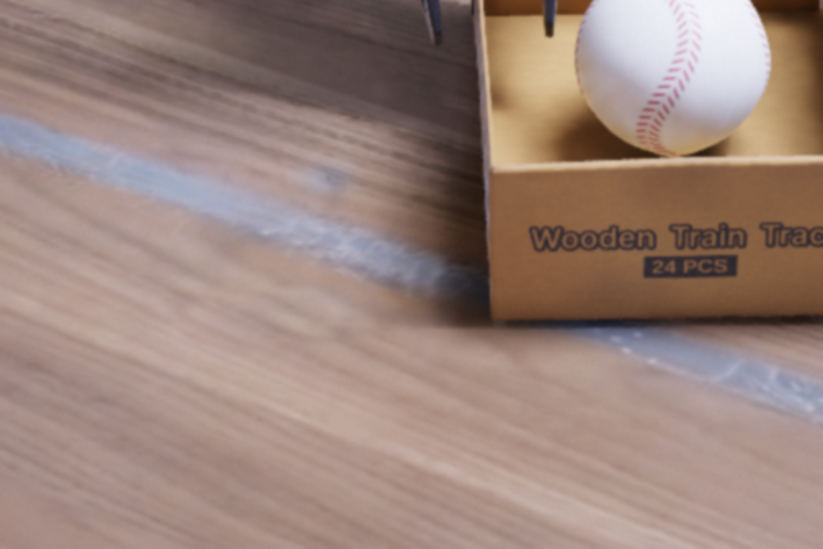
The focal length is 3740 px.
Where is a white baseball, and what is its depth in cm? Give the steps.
Pixel: (650, 51)
Edges: (586, 101), (757, 15)
Size in pixels = √((757 - 586)² + (101 - 15)²) = 191 px
Actual size ≈ 7.1 cm
Depth = focal length × actual size / size in pixels = 3740 × 7.1 / 191 = 139.0 cm
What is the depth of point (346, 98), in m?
1.437
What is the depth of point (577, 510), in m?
1.233
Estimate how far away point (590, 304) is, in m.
1.313
